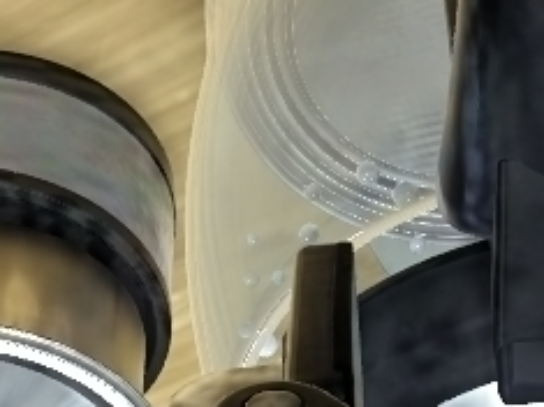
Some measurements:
Q1. Tell me the distance from the camera to pixel [119, 17]. I need it in cm.
A1. 43.3

Q2. What's the distance from my viewpoint to the silver pot at [15, 260] (cm)?
A2. 38.1

Q3. Note to self: check how much farther pixel [181, 350] is from the camera than pixel [21, 84]. I need it in cm.
A3. 11.0

Q4. What depth does the camera see pixel [487, 45] at (cm)?
A4. 17.5

